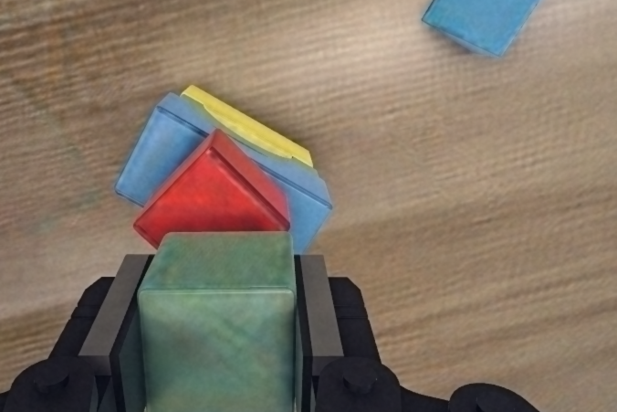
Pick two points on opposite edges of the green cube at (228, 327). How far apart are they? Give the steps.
True size ≈ 2.9 cm
Edges: (139, 328), (295, 327)
Size in the image = √((295 − 139)² + (328 − 327)²) = 156 px
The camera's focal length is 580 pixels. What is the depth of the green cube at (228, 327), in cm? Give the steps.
Distance from the camera = focal length × true size / size in the image = 580 × 2.9 / 156 = 10.8 cm
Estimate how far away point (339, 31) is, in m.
0.248
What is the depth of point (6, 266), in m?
0.280
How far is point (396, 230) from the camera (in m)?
0.275
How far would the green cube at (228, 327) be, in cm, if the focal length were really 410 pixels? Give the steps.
Distance from the camera = focal length × true size / size in the image = 410 × 2.9 / 156 = 7.6 cm
